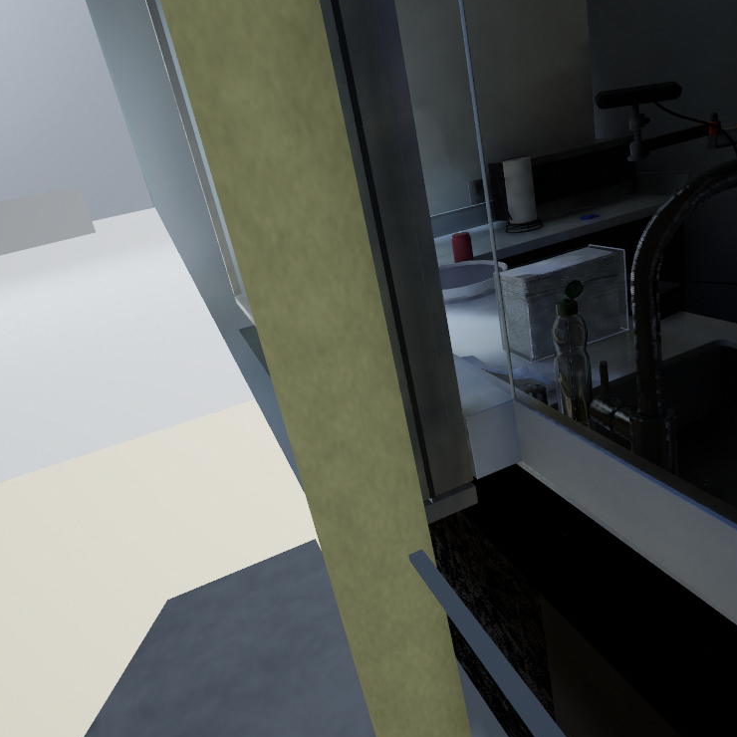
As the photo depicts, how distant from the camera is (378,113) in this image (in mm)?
649

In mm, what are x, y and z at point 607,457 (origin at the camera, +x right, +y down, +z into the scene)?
(270, 100, 643)

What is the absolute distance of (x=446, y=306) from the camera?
1.677 meters

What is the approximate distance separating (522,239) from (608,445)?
1.820 m

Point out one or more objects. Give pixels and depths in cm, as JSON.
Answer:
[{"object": "faucet lever handle", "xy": [607, 407], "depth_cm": 75.3}, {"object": "faucet spout", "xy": [651, 393], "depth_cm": 66.2}]

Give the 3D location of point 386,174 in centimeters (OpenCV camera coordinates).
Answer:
(2.4, -22.2, 67.1)

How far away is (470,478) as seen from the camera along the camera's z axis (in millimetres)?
830

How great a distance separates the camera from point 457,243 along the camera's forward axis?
6.373 ft

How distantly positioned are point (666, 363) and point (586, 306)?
0.201 metres

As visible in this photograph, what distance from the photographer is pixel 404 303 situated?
72.2cm

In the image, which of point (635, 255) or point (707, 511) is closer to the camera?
point (707, 511)

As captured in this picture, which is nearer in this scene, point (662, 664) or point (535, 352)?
point (662, 664)

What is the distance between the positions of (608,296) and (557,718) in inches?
31.98

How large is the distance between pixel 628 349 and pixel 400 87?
738 millimetres

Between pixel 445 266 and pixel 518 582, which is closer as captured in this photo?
pixel 518 582

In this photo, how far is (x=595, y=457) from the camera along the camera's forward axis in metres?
0.665

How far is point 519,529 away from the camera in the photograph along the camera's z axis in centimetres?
109.3

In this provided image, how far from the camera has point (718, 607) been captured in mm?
552
